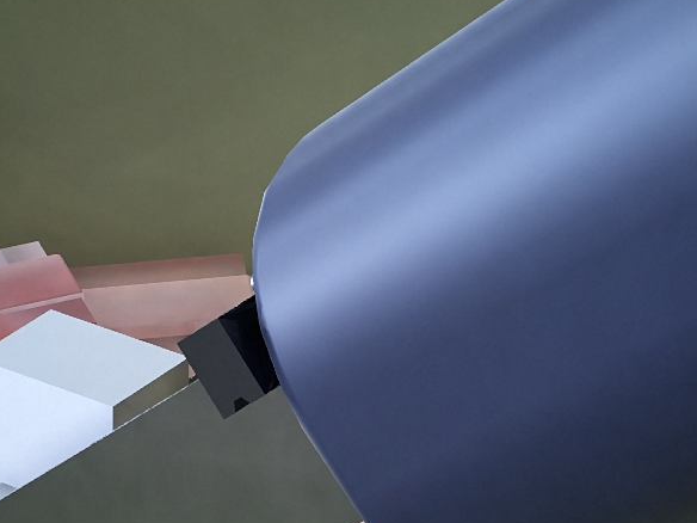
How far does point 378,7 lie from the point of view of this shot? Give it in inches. 31.4 in
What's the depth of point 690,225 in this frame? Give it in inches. 17.0 in
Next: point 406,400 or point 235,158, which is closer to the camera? Point 406,400
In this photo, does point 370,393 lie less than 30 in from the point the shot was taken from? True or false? True
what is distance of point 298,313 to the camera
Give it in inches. 18.0 in
